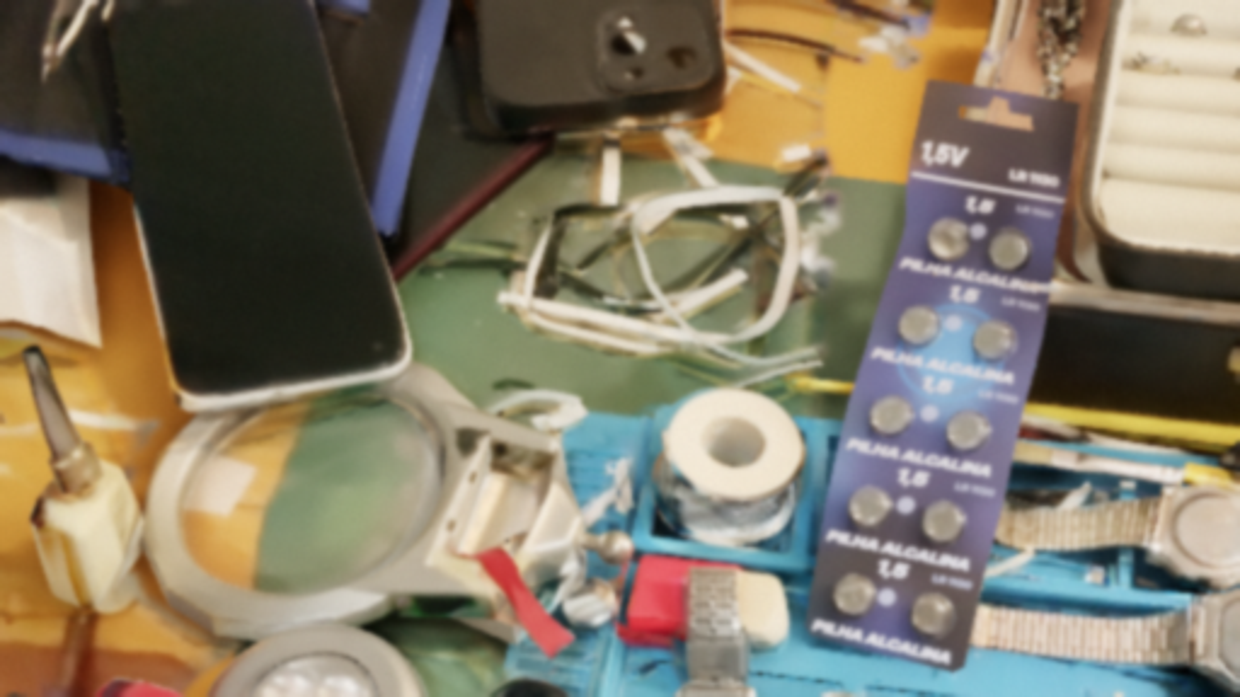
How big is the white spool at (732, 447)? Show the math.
True size ≈ 4.7 cm
Endpoints: (710, 541), (746, 389)
Size in the image = √((746 - 710)² + (541 - 389)²) = 156 px
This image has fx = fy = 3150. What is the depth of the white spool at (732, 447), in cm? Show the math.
Depth = focal length × true size / size in the image = 3150 × 4.7 / 156 = 94.9 cm
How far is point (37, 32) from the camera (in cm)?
104.3
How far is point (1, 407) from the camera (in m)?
0.998
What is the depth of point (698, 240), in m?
1.035
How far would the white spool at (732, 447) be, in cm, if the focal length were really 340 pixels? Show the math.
Depth = focal length × true size / size in the image = 340 × 4.7 / 156 = 10.2 cm
